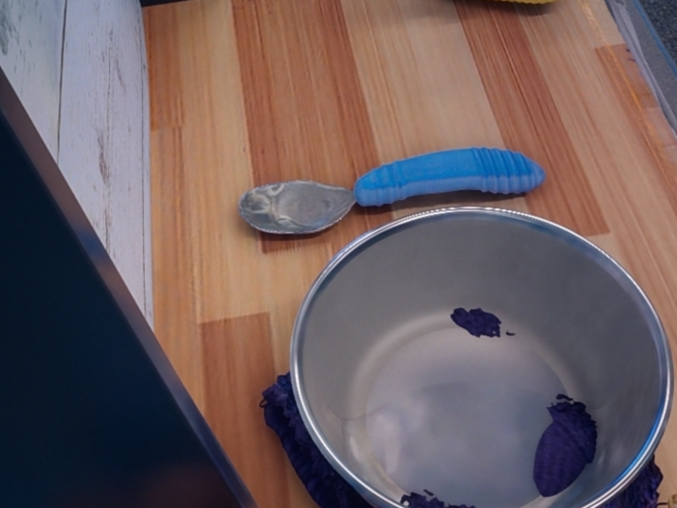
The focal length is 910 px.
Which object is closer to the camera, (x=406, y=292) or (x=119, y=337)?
(x=119, y=337)

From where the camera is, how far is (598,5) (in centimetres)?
47.5

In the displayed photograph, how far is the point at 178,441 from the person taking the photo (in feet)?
0.70

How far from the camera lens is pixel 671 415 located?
0.33 metres

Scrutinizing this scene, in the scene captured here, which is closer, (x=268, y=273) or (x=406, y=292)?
(x=406, y=292)

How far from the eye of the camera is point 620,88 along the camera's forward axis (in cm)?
43.6

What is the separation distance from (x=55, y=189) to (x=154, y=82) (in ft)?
1.09

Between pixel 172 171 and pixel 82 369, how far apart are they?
0.829 ft

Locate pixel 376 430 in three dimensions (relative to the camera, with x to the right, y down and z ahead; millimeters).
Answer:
(13, 62, 319)

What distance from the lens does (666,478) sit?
12.49 inches

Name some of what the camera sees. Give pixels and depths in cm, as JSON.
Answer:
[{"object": "spoon", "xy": [492, 174], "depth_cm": 38.7}, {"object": "silver metal pan", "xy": [409, 420], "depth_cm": 32.0}]

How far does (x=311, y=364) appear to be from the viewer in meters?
0.30

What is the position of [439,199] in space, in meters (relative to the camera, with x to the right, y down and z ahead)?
(0.045, -0.024, 0.403)

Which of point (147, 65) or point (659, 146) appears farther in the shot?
point (147, 65)

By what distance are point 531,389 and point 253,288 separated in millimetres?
124

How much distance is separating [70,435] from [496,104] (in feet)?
0.96

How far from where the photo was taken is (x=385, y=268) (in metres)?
0.33

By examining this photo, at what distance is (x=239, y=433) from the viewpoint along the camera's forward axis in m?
0.34
